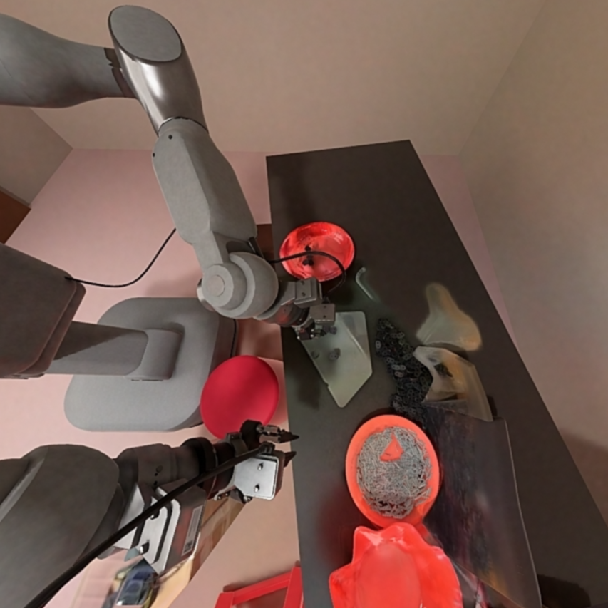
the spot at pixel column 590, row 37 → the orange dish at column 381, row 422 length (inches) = 68
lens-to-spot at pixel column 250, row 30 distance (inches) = 46
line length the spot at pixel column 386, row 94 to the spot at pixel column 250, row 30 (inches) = 35
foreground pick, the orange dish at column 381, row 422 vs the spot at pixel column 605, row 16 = orange dish at column 381, row 422
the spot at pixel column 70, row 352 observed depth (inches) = 31
